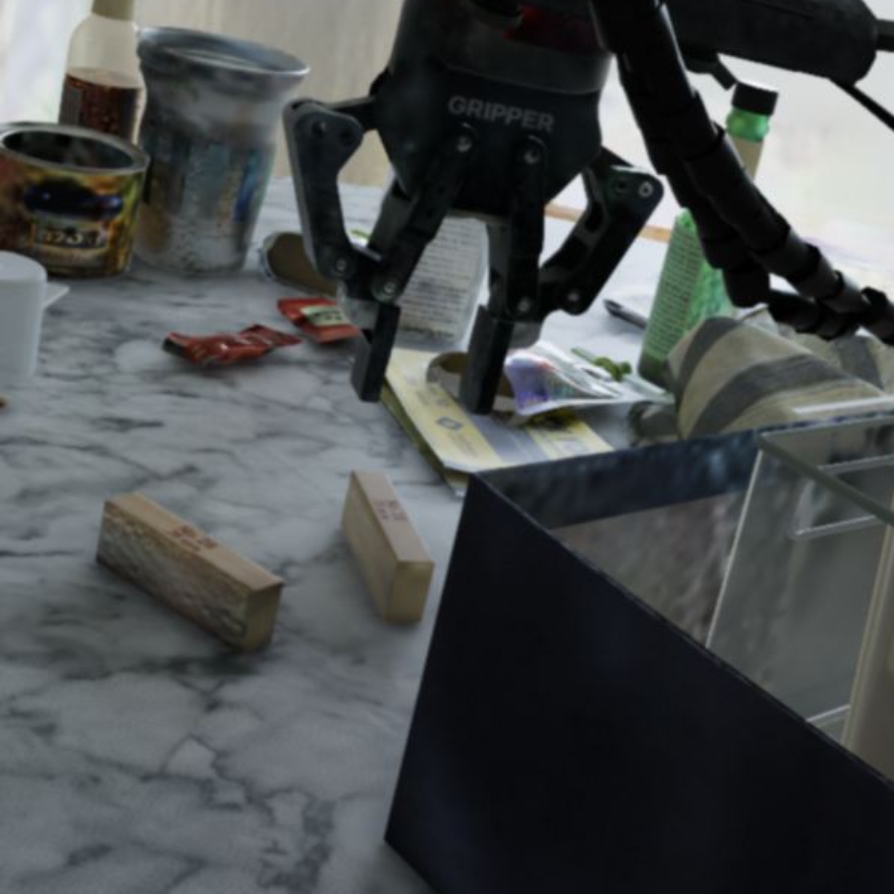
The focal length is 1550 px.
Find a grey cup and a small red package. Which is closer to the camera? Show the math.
Grey cup: pixel (248, 91), depth ~ 84.2 cm
Small red package: pixel (239, 347), depth ~ 75.9 cm
Depths: 75.9 < 84.2
Answer: small red package
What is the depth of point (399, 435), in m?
0.731
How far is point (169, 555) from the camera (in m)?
0.531
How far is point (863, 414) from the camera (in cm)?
54.5
